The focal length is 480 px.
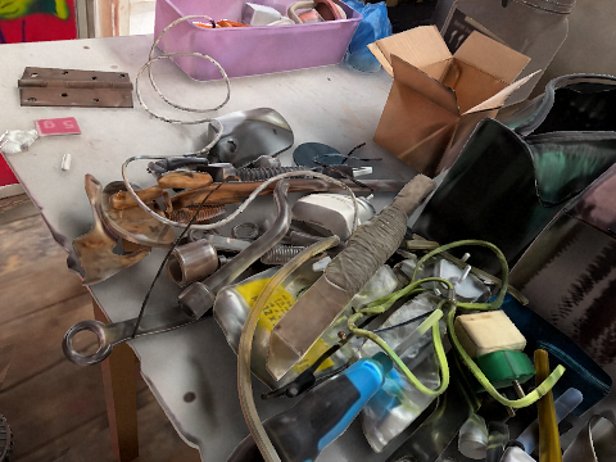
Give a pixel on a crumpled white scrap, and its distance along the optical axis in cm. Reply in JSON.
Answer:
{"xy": [8, 143], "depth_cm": 43.0}

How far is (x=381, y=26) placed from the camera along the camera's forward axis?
0.680 meters

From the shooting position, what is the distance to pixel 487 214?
15.51 inches

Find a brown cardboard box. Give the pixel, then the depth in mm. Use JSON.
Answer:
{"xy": [426, 127], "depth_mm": 521}

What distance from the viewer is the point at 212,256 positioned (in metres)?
0.346

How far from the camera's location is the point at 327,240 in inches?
14.83

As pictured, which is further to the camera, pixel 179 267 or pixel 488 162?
pixel 488 162

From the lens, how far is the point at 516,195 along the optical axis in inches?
14.51

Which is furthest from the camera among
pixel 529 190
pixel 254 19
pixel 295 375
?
pixel 254 19

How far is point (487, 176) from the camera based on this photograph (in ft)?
1.275

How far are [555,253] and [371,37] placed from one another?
458 millimetres

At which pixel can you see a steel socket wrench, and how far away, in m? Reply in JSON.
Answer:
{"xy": [200, 297], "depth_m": 0.330}

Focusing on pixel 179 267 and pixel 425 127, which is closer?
pixel 179 267

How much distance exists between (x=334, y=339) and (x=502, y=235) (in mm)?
170

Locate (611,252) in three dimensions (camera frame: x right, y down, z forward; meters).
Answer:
(0.200, 0.014, 0.317)

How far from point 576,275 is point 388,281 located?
0.132 meters

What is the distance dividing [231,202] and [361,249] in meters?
0.120

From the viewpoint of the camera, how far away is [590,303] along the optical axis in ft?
1.115

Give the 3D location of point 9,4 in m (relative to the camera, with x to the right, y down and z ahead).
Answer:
(-0.727, -0.552, 1.193)

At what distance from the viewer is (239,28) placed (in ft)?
1.829
